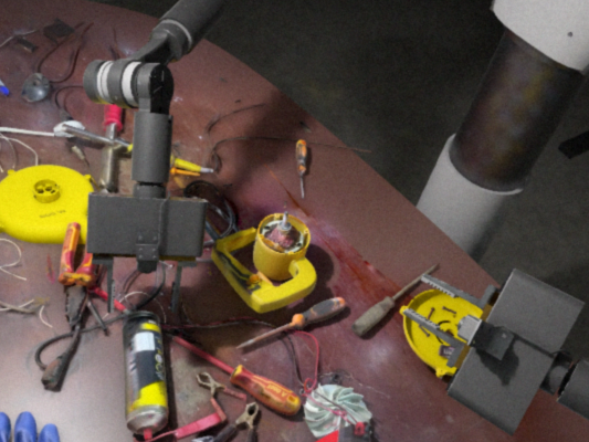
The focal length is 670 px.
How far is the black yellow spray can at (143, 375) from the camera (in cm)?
84.5
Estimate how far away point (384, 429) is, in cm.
97.2
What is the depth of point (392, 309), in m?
1.118
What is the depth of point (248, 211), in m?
1.181
